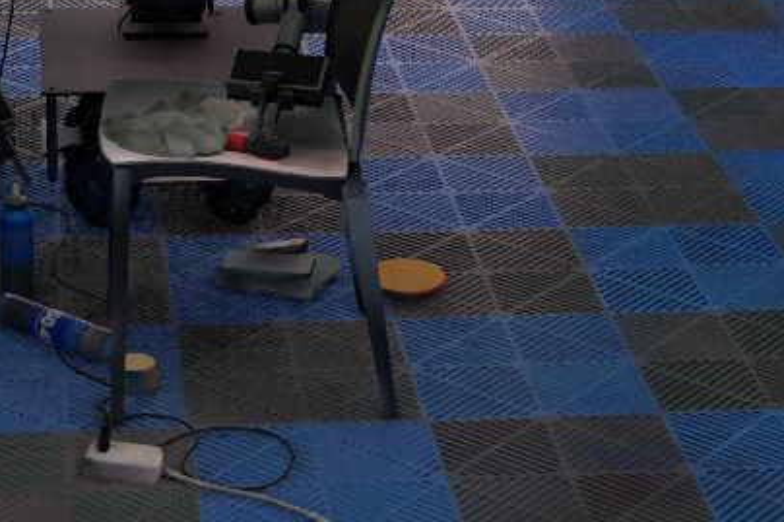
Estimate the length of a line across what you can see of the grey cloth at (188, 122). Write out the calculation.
Physical size ≈ 24.7 cm
Edge pixels: (101, 122), (248, 122)
Size in the image = 248 - 101 = 147 px
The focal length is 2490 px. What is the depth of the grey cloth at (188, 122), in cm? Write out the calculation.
Distance from the camera = focal length · physical size / size in the image = 2490 · 24.7 / 147 = 418.4 cm
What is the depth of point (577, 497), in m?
3.915
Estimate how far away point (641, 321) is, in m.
4.534
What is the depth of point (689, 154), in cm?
533.2
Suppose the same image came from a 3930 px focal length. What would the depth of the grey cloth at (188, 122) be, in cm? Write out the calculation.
Distance from the camera = focal length · physical size / size in the image = 3930 · 24.7 / 147 = 660.3 cm
